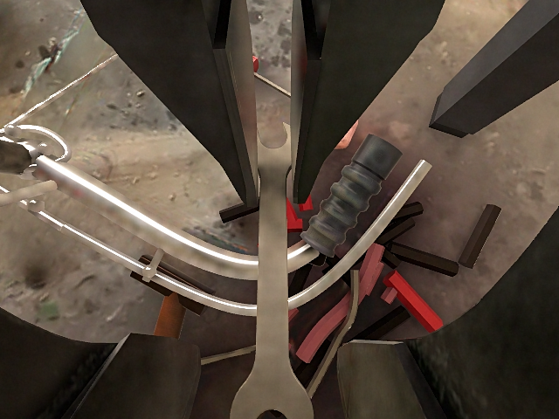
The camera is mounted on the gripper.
Prompt: how far between the open-ended wrench @ (258, 388) and the bent metal bar @ (347, 321)
Report lengths in centimeters. Answer in a sentence.
Response: That's roughly 21.0 centimetres.

Prompt: Which object has the greater depth, the bent metal bar @ (347, 321) or point (544, 278)? Answer in a sentence.
Response: It would be the bent metal bar @ (347, 321).

Prompt: Is point (412, 17) nearer the camera than point (420, 254), or is it the reverse? Tell me briefly.
Response: Should be point (412, 17).

Prompt: Estimate how far from the lens point (136, 274) is. Report lengths in centimeters. Answer in a sentence.
Response: That's 29.6 centimetres.

Prompt: Looking at this photo, what's the depth of point (333, 123) (centimeters)? Tell me briefly.
Response: Somewhere near 8.6 centimetres.

